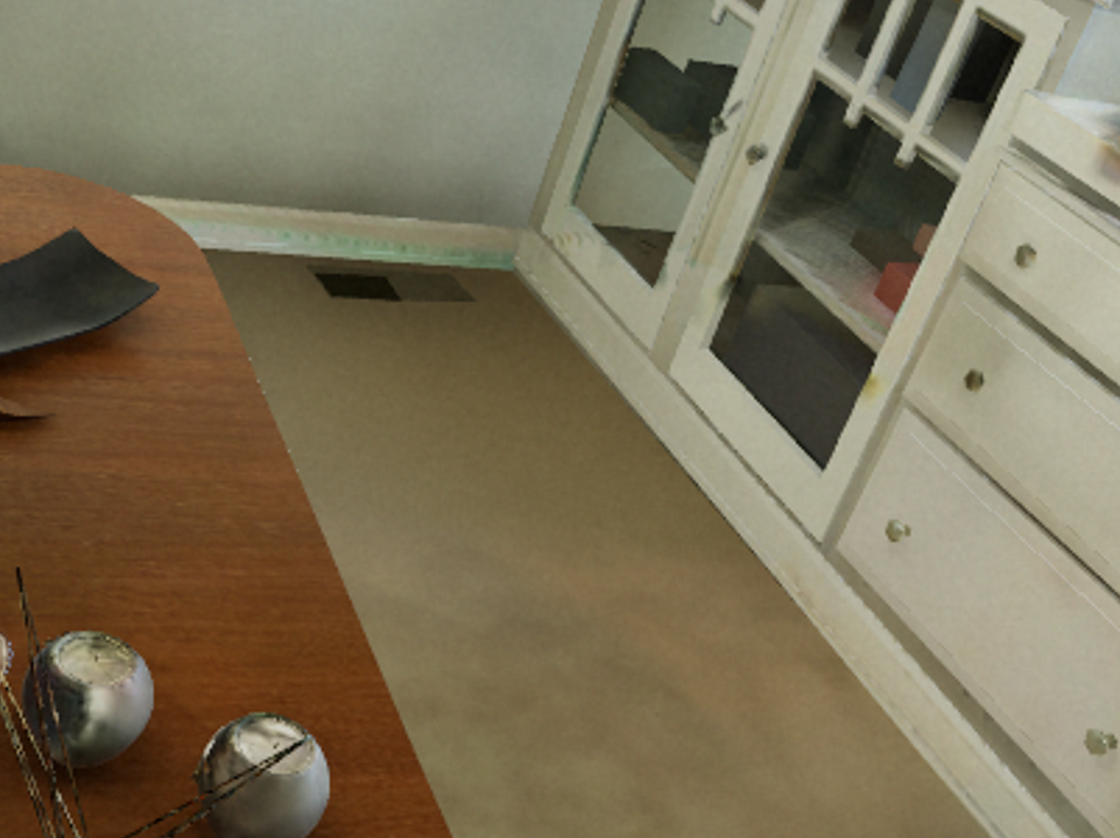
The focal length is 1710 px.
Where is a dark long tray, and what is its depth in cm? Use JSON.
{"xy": [46, 283], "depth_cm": 123.0}
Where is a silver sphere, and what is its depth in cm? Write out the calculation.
Pixel: (96, 652)
Edges: (59, 659), (131, 659)
Apparent size = 131 - 59 = 72 px
Physical size ≈ 3.5 cm
Distance = focal length × physical size / apparent size = 1710 × 3.5 / 72 = 83.1 cm
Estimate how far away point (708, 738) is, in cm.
234.9
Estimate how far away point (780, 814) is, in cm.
225.1
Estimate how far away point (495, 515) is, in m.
2.696
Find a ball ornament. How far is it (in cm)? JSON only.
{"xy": [247, 833], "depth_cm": 79.8}
